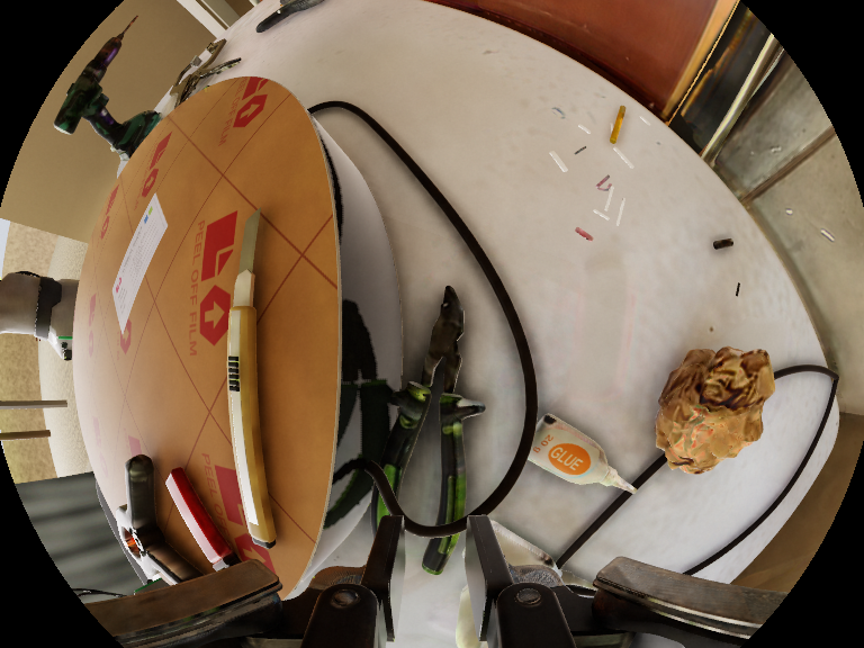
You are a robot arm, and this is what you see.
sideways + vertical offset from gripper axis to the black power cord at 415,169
left 0.5 inches and up 7.3 inches

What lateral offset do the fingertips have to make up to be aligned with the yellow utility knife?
left 3.3 inches

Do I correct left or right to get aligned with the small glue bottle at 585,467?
right

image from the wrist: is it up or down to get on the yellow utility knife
up

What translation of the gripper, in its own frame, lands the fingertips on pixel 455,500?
right 0.5 inches, down 0.8 inches and forward 2.8 inches

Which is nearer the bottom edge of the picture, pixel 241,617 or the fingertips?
pixel 241,617

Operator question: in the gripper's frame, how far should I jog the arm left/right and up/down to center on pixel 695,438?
right 5.0 inches and up 0.7 inches

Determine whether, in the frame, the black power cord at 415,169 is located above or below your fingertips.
above

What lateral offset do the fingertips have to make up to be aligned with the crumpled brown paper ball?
right 5.1 inches

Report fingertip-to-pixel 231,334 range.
4.5 inches

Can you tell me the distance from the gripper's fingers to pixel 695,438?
5.1 inches

